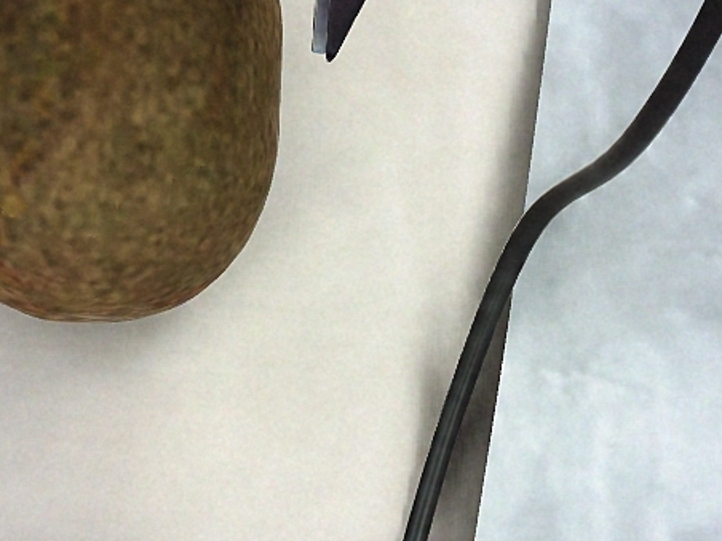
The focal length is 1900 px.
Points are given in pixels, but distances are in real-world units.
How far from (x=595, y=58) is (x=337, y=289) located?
5.2 centimetres

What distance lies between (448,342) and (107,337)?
0.165 ft

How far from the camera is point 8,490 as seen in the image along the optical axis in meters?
0.271

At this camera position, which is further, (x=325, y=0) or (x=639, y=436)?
(x=639, y=436)

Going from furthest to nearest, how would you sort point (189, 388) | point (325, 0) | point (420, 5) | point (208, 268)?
point (420, 5) → point (189, 388) → point (208, 268) → point (325, 0)

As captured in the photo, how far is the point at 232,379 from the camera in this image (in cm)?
27.8

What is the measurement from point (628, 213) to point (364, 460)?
0.052 m

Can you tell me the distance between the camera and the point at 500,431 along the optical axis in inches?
10.45

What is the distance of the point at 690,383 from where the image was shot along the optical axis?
25.9 centimetres

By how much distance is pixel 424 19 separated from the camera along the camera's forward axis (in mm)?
299

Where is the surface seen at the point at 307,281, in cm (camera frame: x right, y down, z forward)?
(-0.8, 0.2, 28.4)

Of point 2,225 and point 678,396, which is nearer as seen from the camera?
point 2,225

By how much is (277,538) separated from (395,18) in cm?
8.5

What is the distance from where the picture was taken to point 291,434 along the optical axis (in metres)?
0.276

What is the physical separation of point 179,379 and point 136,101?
0.056 m

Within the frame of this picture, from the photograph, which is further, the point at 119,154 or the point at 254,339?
the point at 254,339

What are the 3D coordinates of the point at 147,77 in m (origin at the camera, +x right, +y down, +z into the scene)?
(-0.027, -0.024, 0.237)

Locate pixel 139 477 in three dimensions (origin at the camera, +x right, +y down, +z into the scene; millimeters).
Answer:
(-32, 30, 273)

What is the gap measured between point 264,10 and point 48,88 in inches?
1.36

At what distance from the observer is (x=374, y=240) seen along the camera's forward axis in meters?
0.287

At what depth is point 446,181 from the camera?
0.291 m

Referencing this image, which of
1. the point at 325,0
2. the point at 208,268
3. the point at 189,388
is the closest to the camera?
the point at 325,0

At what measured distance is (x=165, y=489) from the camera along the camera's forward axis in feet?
0.894
